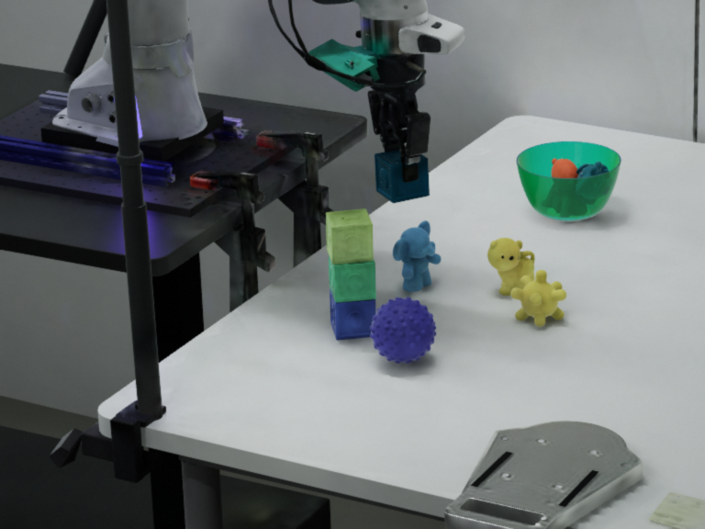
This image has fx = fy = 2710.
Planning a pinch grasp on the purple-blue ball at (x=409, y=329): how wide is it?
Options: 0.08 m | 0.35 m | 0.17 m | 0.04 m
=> 0.08 m
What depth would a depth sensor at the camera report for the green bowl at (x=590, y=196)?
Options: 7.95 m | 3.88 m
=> 3.88 m
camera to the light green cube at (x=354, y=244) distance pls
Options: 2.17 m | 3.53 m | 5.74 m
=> 3.53 m
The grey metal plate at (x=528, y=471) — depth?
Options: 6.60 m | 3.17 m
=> 3.17 m
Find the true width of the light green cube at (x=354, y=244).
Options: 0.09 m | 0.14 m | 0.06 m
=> 0.06 m
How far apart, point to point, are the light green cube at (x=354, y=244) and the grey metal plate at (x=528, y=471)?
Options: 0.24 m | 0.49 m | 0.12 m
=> 0.49 m
